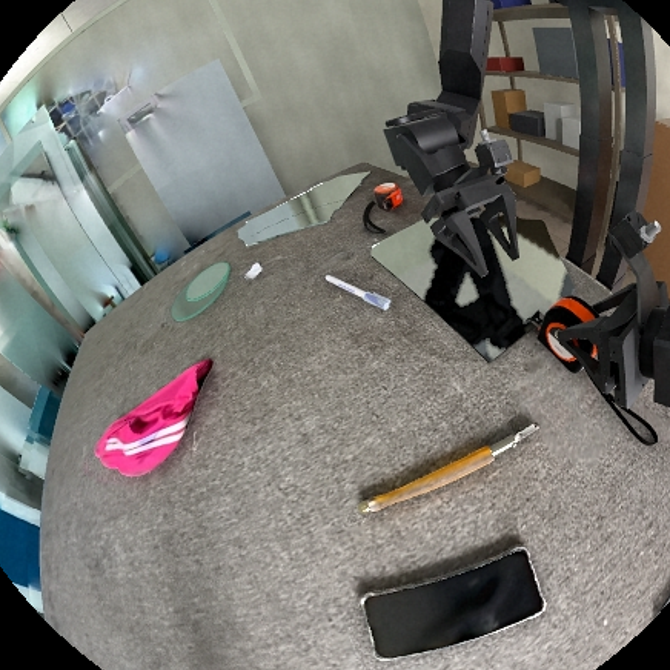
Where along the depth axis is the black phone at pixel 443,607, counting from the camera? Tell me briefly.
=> Around 5.9 inches.
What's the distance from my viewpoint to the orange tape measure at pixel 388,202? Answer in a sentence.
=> That's 21.2 inches.
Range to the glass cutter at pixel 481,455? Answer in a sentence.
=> It's roughly 8.7 inches from the lens.
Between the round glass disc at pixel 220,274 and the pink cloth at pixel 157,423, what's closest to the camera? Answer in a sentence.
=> It looks like the pink cloth is nearer.
